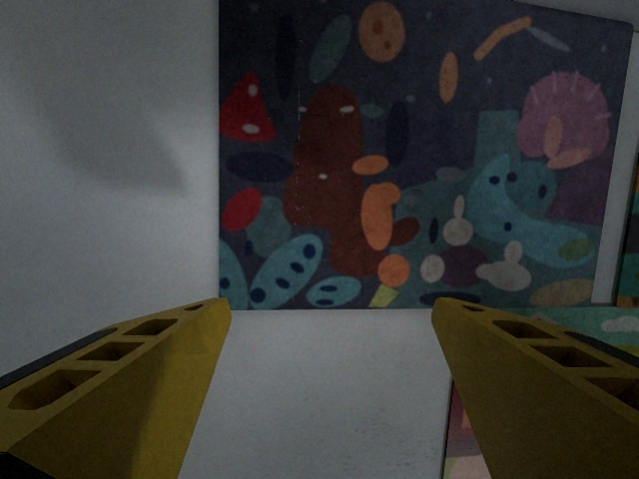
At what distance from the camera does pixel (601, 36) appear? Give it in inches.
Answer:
Approximately 6 in
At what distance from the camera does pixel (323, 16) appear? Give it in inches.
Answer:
Approximately 5 in
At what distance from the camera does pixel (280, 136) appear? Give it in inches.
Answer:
Approximately 5 in
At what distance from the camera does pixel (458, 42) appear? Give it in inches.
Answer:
Approximately 6 in
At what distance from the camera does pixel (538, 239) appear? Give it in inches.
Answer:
Approximately 6 in
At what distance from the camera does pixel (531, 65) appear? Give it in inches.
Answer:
Approximately 6 in
